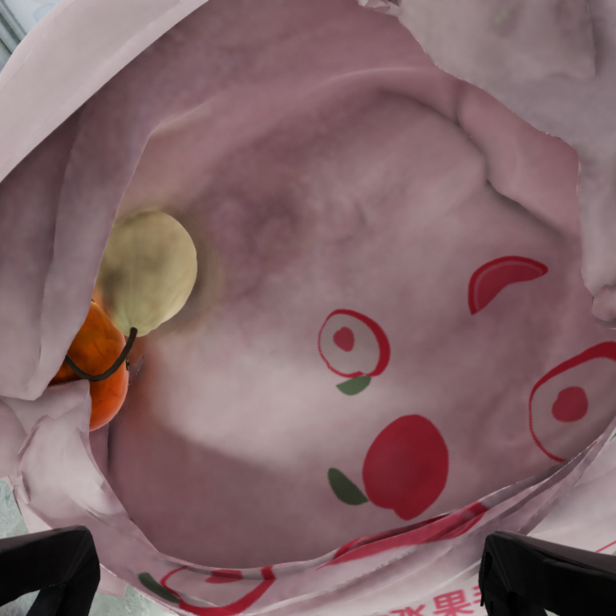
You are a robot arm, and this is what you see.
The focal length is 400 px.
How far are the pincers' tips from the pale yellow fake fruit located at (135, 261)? It's 0.150m.
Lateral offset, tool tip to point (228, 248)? Around 0.039m left.
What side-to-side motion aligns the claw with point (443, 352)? About 0.074m right.
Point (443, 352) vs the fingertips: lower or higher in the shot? In the shot, point (443, 352) appears higher than the fingertips.
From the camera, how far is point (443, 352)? Depth: 0.191m.
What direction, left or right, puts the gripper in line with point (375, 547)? Confirmed: right.
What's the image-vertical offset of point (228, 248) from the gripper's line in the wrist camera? Should be 0.082m up.
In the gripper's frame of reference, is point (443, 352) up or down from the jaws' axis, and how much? Offset is 0.027m up.
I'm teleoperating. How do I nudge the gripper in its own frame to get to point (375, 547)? The gripper should go 0.025m right, 0.015m down and 0.029m forward.
